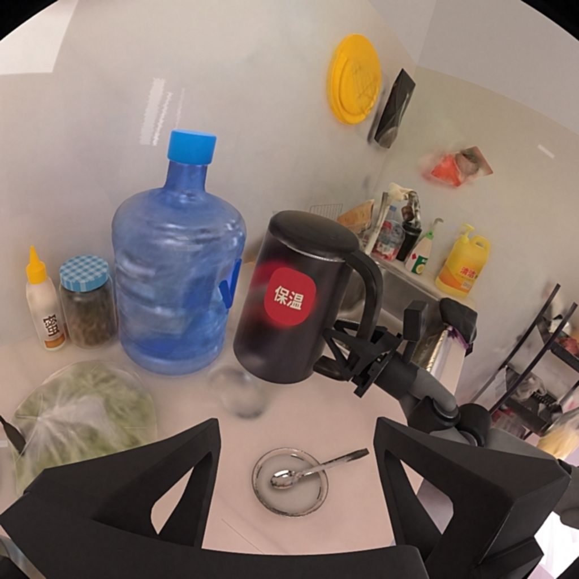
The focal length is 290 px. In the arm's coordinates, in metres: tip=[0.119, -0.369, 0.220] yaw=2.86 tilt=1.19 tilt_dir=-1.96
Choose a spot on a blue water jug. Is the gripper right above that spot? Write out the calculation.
Blue water jug: pixel (163, 329)
Where the gripper would land: (229, 534)
Gap right in the image ≈ -0.127 m
Gap up in the image ≈ 0.207 m
Image right, in the arm's axes = (cos(yaw), sin(yaw)) = (cos(2.86), sin(2.86)) = (-0.961, 0.278)
Image up, in the arm's axes = (-sin(yaw), cos(yaw)) = (-0.278, -0.961)
Move = gap right × image right + gap up × image up = -0.127 × (-0.961, 0.278) + 0.207 × (-0.278, -0.961) = (0.065, -0.234) m
Goal = tip + move = (0.119, -0.369) + (0.065, -0.234) = (0.184, -0.603) m
Distance to move = √(0.065² + (-0.234)²) = 0.243 m
Lined up (within 0.02 m)? 0.243 ≥ 0.02, so no
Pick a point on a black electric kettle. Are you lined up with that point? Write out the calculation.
Black electric kettle: pixel (275, 337)
Where the gripper would land: (229, 534)
Gap right in the image ≈ 0.022 m
Gap up in the image ≈ 0.252 m
Image right, in the arm's axes = (cos(yaw), sin(yaw)) = (cos(2.86), sin(2.86)) = (-0.961, 0.278)
Image up, in the arm's axes = (-sin(yaw), cos(yaw)) = (-0.278, -0.961)
Move = gap right × image right + gap up × image up = 0.022 × (-0.961, 0.278) + 0.252 × (-0.278, -0.961) = (-0.091, -0.236) m
Goal = tip + move = (0.119, -0.369) + (-0.091, -0.236) = (0.028, -0.605) m
Distance to move = √((-0.091)² + (-0.236)²) = 0.253 m
Lined up (within 0.02 m)? 0.253 ≥ 0.02, so no
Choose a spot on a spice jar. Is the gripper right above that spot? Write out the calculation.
Spice jar: pixel (87, 329)
Where the gripper would land: (229, 534)
Gap right in the image ≈ -0.260 m
Gap up in the image ≈ 0.218 m
Image right, in the arm's axes = (cos(yaw), sin(yaw)) = (cos(2.86), sin(2.86)) = (-0.961, 0.278)
Image up, in the arm's axes = (-sin(yaw), cos(yaw)) = (-0.278, -0.961)
Move = gap right × image right + gap up × image up = -0.260 × (-0.961, 0.278) + 0.218 × (-0.278, -0.961) = (0.189, -0.282) m
Goal = tip + move = (0.119, -0.369) + (0.189, -0.282) = (0.308, -0.651) m
Distance to move = √(0.189² + (-0.282)²) = 0.339 m
Lined up (within 0.02 m)? 0.339 ≥ 0.02, so no
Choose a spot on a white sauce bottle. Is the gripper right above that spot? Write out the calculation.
White sauce bottle: pixel (42, 309)
Where the gripper would land: (229, 534)
Gap right in the image ≈ -0.322 m
Gap up in the image ≈ 0.191 m
Image right, in the arm's axes = (cos(yaw), sin(yaw)) = (cos(2.86), sin(2.86)) = (-0.961, 0.278)
Image up, in the arm's axes = (-sin(yaw), cos(yaw)) = (-0.278, -0.961)
Move = gap right × image right + gap up × image up = -0.322 × (-0.961, 0.278) + 0.191 × (-0.278, -0.961) = (0.256, -0.273) m
Goal = tip + move = (0.119, -0.369) + (0.256, -0.273) = (0.375, -0.642) m
Distance to move = √(0.256² + (-0.273)²) = 0.374 m
Lined up (within 0.02 m)? 0.374 ≥ 0.02, so no
